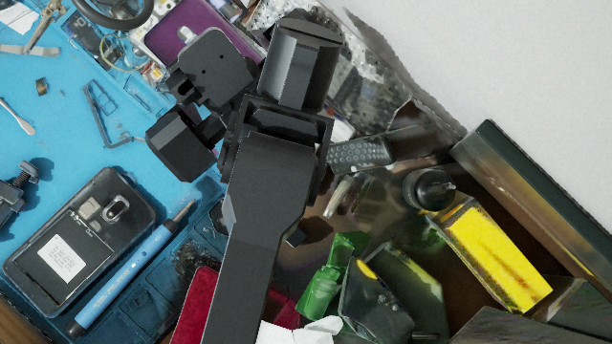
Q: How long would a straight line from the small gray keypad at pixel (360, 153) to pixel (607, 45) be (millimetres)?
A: 607
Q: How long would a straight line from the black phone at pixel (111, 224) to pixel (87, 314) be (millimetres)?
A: 89
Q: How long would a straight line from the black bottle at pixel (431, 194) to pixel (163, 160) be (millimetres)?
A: 241
